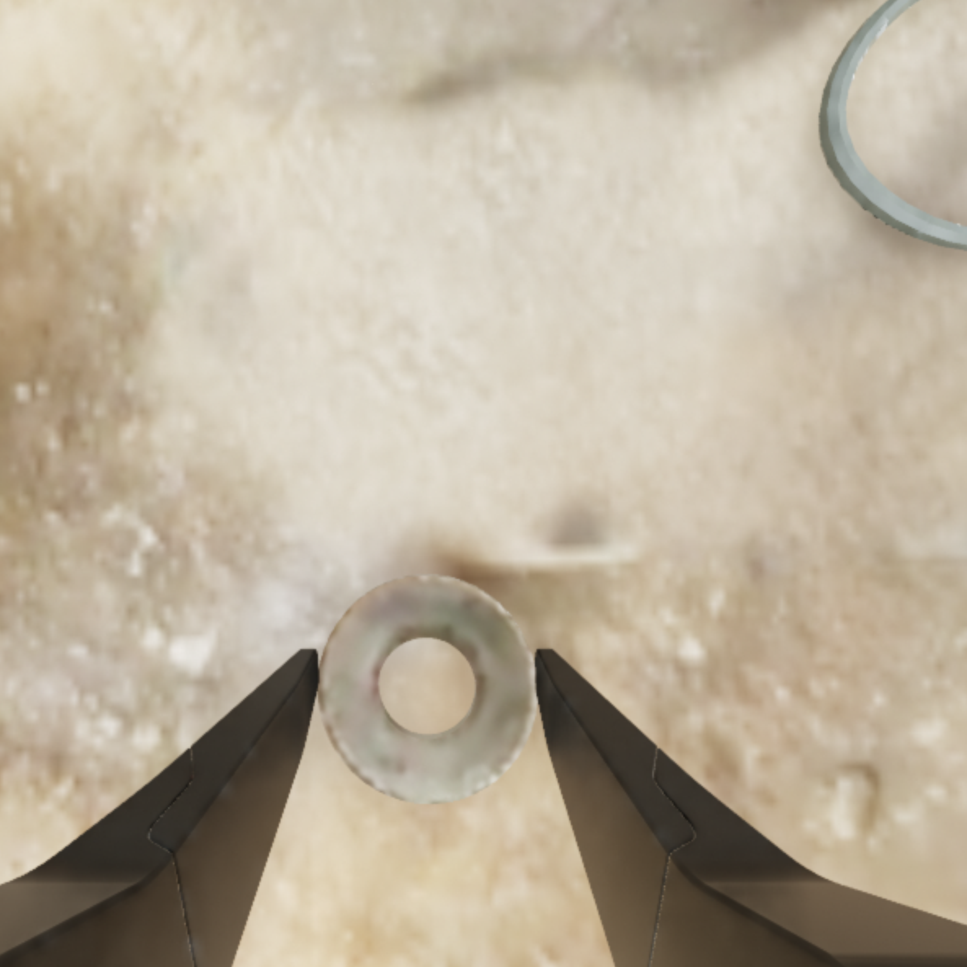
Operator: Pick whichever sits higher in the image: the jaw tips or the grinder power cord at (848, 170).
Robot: The grinder power cord at (848, 170).
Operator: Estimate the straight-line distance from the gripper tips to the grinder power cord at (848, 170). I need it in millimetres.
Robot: 180 mm.
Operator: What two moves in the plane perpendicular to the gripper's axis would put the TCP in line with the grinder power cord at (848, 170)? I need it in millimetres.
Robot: Right: 119 mm; up: 128 mm.
